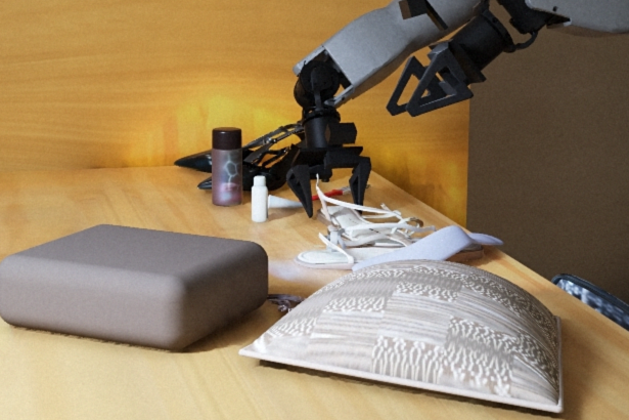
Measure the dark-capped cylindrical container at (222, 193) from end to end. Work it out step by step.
Actual span ~ 9.2 cm
Edge pixels: (227, 149), (227, 206)
Span in the image = 206 - 149 = 57 px
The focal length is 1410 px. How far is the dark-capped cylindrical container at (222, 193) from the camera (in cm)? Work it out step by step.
Distance from the camera = focal length * actual span / span in the image = 1410 * 9.2 / 57 = 227.6 cm
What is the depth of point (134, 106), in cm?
259.4
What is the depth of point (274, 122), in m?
2.667
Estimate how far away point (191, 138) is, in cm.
263.3
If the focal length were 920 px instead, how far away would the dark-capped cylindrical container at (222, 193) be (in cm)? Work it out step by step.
Distance from the camera = focal length * actual span / span in the image = 920 * 9.2 / 57 = 148.5 cm
